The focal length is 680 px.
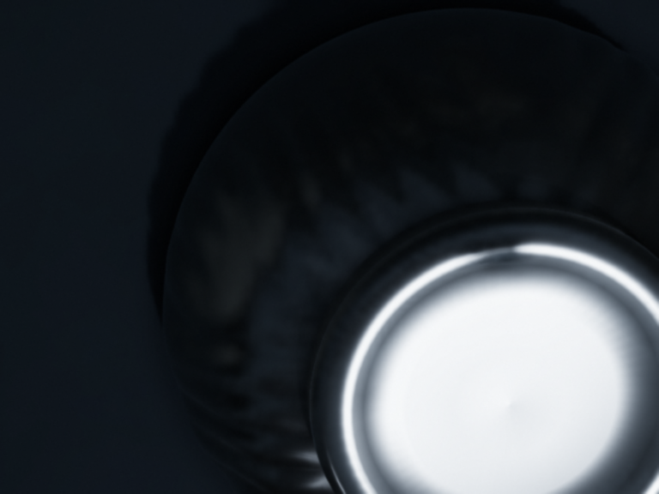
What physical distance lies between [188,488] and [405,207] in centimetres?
9.4

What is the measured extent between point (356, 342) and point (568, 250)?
0.100 feet

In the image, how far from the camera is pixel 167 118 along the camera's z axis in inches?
5.34

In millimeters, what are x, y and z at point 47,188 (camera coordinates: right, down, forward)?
(-57, -12, 138)

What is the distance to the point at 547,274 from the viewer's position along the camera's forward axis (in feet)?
0.30

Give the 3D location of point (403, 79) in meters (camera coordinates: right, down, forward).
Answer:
(0.011, -0.026, 0.105)

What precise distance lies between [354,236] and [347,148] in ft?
0.04

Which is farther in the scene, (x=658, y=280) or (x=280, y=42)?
(x=280, y=42)

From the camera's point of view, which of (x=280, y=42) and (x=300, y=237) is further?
(x=280, y=42)

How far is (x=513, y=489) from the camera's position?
100 millimetres

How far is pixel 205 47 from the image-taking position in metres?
0.13

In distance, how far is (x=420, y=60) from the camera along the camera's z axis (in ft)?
0.35

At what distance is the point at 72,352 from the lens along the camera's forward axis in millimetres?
147

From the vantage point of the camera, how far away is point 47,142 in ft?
0.45

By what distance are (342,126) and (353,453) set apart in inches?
1.88

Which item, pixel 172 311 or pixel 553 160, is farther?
pixel 172 311

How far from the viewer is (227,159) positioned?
0.384 ft

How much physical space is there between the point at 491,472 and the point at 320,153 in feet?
0.17

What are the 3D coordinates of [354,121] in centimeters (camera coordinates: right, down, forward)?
(0.4, -1.9, 10.4)

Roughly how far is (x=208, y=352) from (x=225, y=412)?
0.01 meters

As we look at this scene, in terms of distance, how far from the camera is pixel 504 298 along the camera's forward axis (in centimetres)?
9.3
